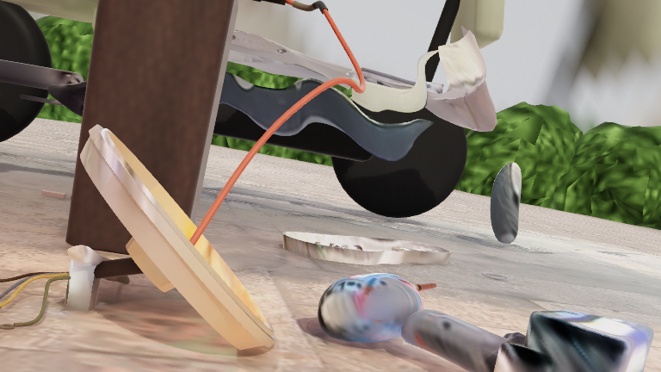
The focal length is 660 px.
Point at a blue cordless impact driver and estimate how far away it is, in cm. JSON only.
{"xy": [342, 309], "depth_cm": 53.8}
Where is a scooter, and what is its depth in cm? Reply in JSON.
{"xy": [398, 149], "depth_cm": 141.4}
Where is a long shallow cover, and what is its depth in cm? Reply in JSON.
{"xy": [358, 246], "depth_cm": 100.4}
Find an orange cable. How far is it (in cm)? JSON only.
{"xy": [330, 83], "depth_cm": 61.1}
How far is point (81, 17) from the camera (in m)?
1.671
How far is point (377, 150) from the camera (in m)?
1.411
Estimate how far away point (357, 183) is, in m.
1.924
